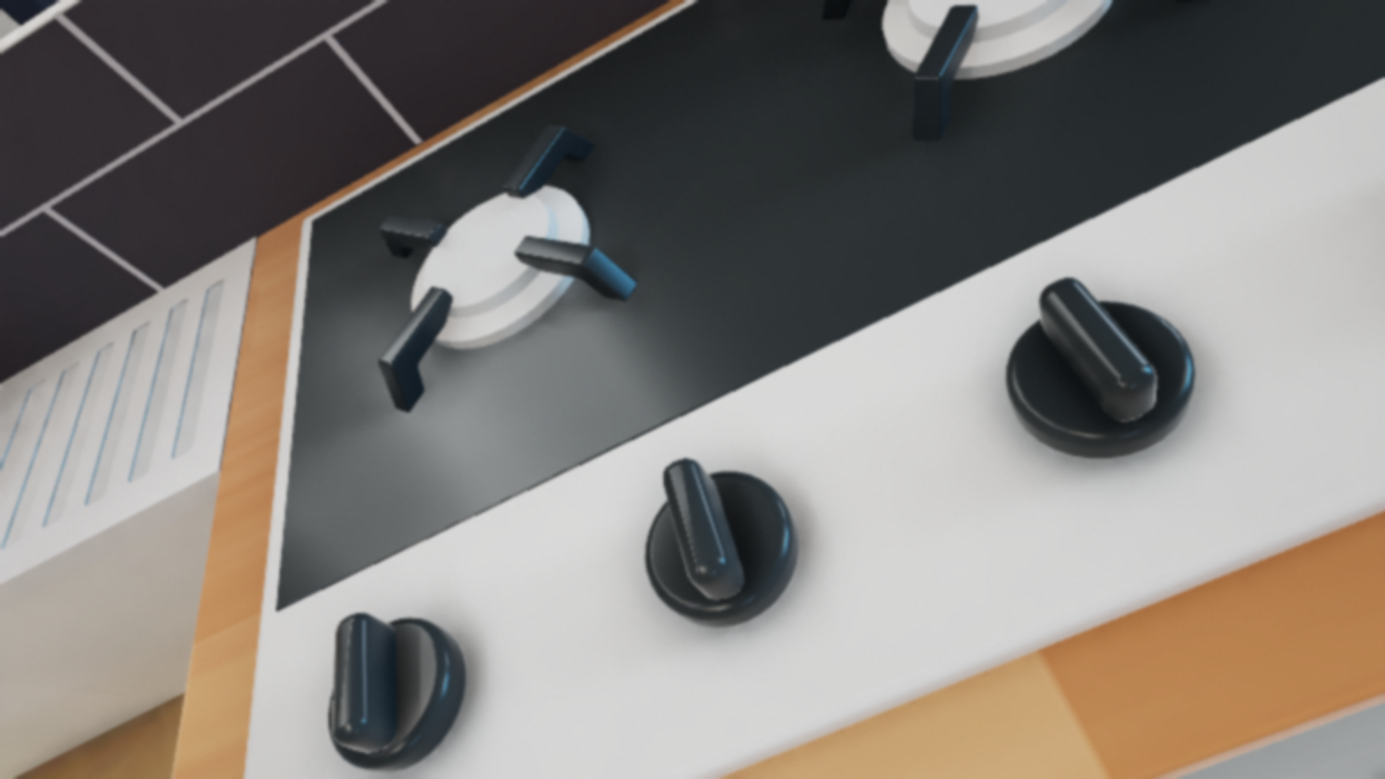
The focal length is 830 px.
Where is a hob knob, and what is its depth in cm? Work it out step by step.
Position in the image: (1057, 384)
Edge pixels: (1063, 454), (1136, 306)
Apparent size = sqrt((1136 - 1063)^2 + (454 - 306)^2) = 165 px
Real size: about 3.0 cm
Distance from the camera = focal length * real size / apparent size = 830 * 3.0 / 165 = 15.1 cm
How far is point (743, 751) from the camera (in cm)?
14.4
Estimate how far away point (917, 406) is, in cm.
16.7
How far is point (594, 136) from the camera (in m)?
0.267
